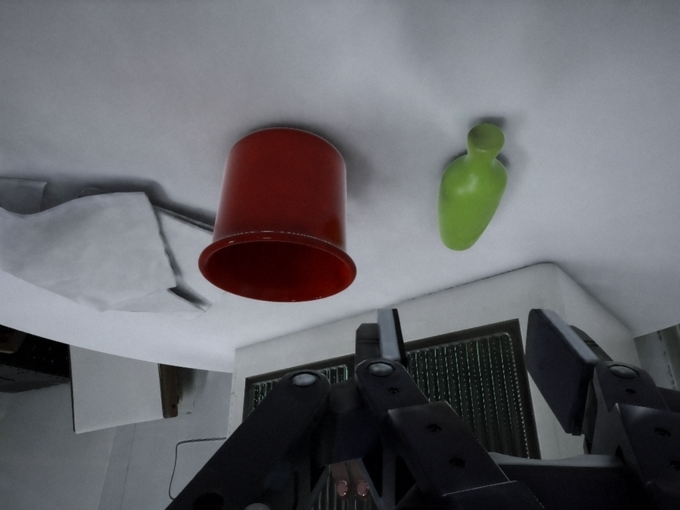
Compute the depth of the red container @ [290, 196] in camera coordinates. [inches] About 10.6in
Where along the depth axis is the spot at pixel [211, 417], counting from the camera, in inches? About 45.6in
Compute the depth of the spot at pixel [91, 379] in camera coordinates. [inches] About 53.9in
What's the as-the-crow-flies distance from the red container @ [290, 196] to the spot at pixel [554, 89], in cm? About 15.6cm
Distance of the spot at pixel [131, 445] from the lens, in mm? About 1284mm
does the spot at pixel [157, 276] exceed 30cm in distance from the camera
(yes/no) Yes
